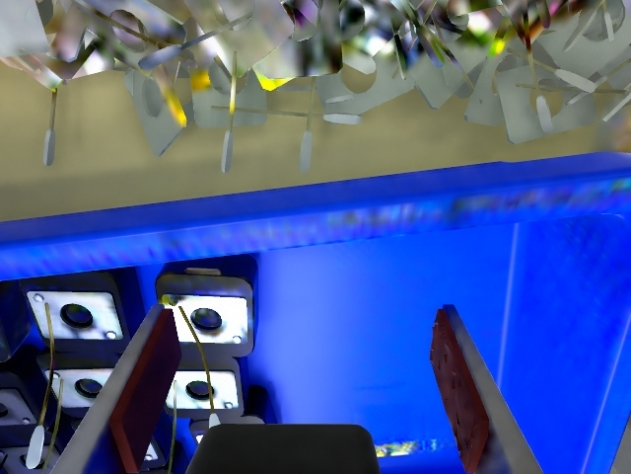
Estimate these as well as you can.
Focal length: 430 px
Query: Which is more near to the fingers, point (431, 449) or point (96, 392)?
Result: Point (96, 392)
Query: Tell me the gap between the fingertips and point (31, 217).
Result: Roughly 15.8 centimetres
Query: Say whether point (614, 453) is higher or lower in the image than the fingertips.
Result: Lower
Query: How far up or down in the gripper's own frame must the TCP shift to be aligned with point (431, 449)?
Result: Down by 17.8 centimetres
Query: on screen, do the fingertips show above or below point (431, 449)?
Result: Above
